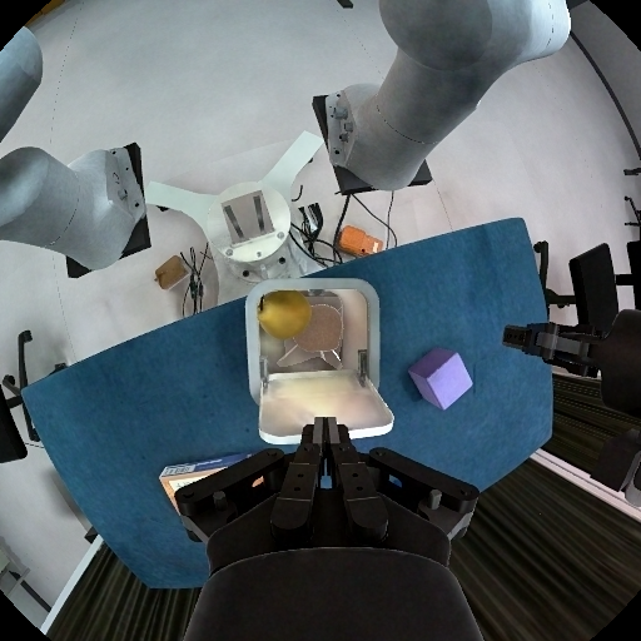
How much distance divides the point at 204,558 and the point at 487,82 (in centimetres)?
87.3

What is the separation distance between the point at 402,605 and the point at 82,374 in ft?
1.91

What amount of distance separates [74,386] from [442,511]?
595mm

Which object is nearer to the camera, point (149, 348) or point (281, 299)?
point (281, 299)

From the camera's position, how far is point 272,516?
77mm

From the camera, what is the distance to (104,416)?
0.41 meters

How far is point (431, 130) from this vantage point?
273 millimetres

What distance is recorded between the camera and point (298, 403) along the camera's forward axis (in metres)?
0.27

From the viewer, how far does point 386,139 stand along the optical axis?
1.063 feet

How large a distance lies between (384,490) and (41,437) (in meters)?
0.70

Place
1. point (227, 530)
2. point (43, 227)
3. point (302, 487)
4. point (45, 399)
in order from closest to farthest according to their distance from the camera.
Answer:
point (227, 530)
point (302, 487)
point (43, 227)
point (45, 399)

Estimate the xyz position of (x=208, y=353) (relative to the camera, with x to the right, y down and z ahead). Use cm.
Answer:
(-17.8, 5.3, 43.2)

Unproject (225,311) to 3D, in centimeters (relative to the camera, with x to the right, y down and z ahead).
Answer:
(-14.7, -1.5, 43.3)

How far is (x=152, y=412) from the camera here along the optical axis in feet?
1.38

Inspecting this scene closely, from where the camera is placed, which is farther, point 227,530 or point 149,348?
point 149,348

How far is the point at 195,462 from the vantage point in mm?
433

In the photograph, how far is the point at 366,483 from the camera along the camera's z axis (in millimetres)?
99
